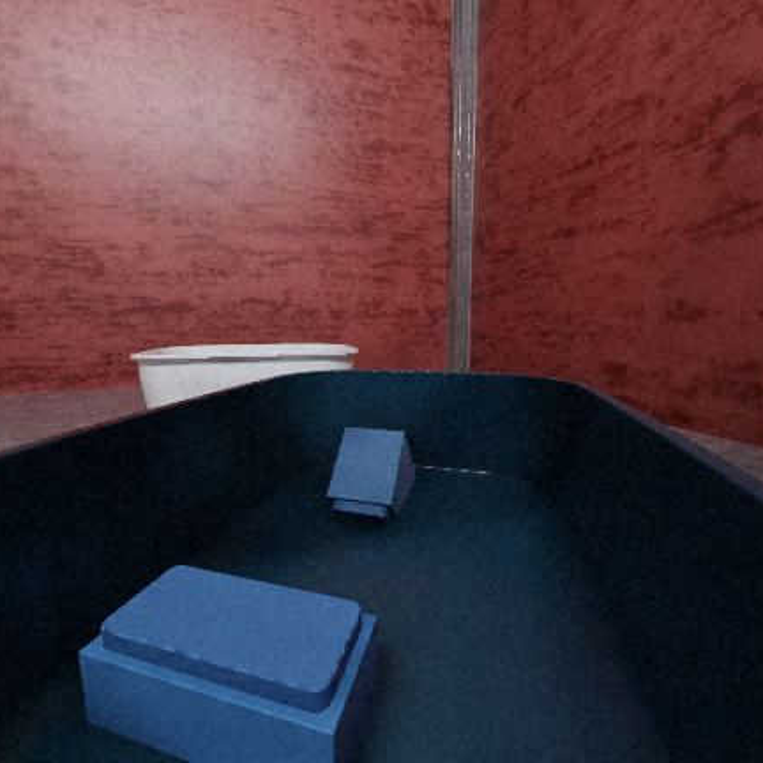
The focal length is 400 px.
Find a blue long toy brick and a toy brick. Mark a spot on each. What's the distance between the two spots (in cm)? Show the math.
Blue long toy brick: pixel (191, 682), depth ≈ 8.5 cm
Toy brick: pixel (378, 483), depth ≈ 18.9 cm
Difference in the image plane ≈ 4.8 cm
Depth difference = 18.9 − 8.5 = 10.4 cm
Straight-line distance = √(difference in the image plane² + depth difference²) = √(4.8² + 10.4²) = 11.5 cm
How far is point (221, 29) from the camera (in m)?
0.612
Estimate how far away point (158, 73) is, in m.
0.594
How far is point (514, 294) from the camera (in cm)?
66.6
